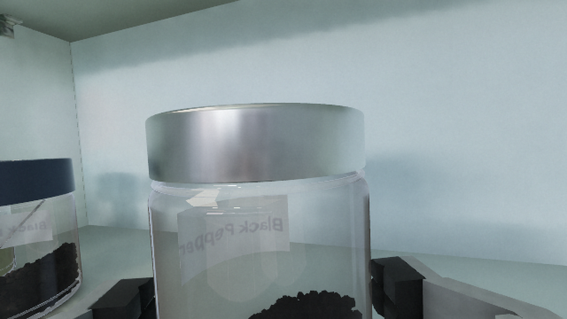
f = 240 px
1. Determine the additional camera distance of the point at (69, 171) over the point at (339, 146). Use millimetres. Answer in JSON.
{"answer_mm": 121}
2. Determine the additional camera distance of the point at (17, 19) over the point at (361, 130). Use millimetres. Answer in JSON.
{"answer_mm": 207}
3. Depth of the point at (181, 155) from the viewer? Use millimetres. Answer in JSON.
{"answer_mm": 58}
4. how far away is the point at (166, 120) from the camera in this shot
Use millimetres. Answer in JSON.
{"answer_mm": 60}
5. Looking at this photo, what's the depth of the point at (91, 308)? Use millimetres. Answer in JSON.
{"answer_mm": 61}
